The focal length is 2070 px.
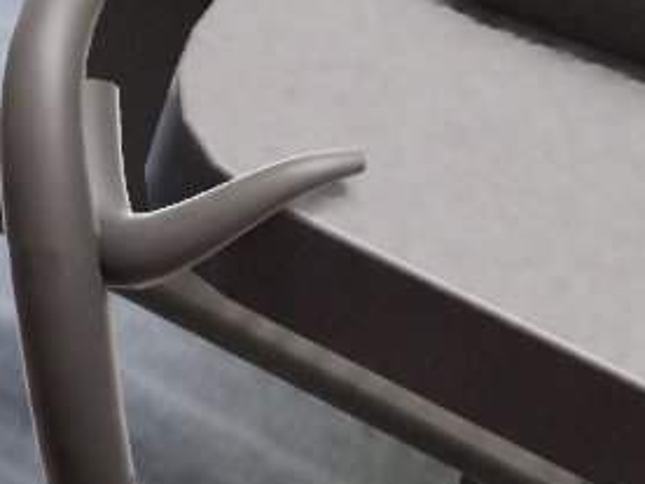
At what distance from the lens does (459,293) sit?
243 mm

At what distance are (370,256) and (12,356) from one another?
99.8cm

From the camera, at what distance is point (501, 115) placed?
0.857ft

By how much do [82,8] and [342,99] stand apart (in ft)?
0.113

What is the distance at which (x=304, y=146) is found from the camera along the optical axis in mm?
252

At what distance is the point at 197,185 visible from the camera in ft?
0.830

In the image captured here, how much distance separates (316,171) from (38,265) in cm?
3.6

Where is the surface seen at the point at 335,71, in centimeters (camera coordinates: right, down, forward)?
(0.2, -2.1, 26.1)

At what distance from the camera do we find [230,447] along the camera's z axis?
3.983ft

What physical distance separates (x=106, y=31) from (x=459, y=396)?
2.564ft

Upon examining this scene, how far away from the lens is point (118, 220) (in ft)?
0.828

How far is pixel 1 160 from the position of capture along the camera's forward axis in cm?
24.7

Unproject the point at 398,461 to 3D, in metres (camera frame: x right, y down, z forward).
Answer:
(0.044, 0.129, 1.230)

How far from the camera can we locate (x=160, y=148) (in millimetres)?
262

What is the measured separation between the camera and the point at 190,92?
0.834 feet

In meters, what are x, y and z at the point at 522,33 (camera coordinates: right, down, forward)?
(0.026, -0.027, 0.270)

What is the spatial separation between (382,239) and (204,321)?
0.911 metres
